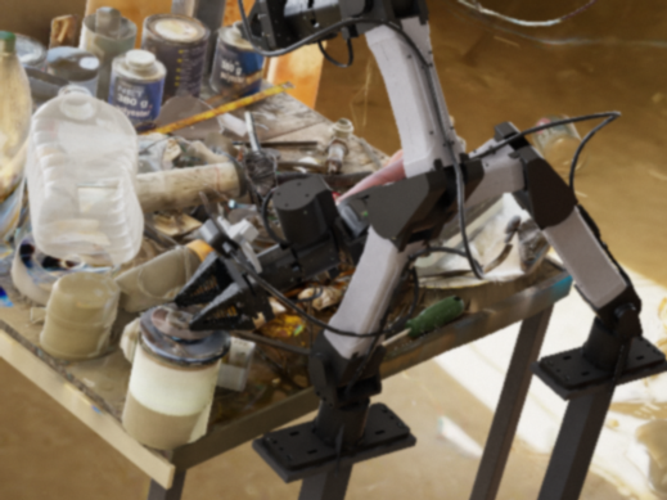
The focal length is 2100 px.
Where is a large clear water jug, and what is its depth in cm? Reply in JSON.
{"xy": [93, 185], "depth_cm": 280.0}
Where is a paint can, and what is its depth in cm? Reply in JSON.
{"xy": [171, 423], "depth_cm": 262.5}
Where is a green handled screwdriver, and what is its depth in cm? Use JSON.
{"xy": [440, 310], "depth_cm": 300.8}
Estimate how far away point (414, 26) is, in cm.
245.0
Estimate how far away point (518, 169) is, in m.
2.685
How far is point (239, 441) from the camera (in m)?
2.738
